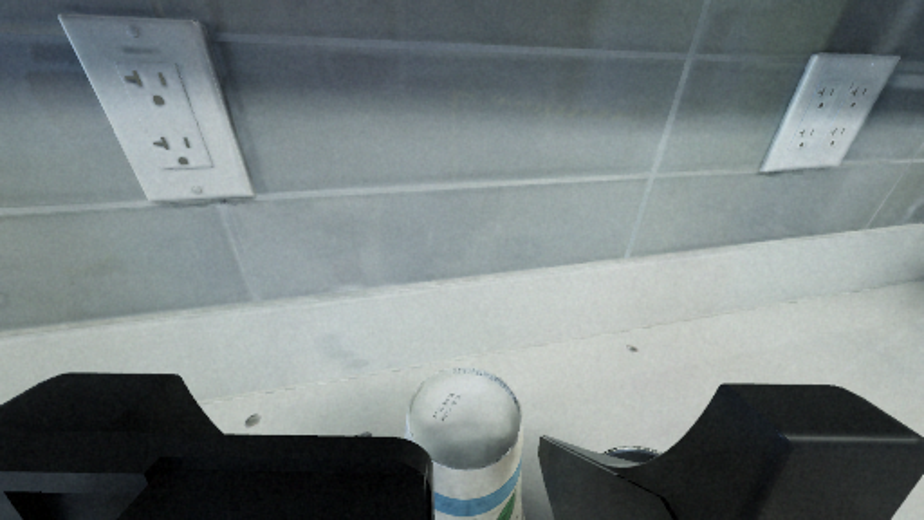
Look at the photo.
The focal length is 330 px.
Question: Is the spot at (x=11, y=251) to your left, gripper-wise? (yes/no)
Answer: Yes

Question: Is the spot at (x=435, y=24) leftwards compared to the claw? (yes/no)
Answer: Yes

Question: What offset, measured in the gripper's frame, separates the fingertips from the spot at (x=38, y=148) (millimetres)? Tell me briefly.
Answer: Should be 280mm left, 120mm up and 120mm forward.

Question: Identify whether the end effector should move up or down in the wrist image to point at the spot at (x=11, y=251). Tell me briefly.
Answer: Up, in the image.

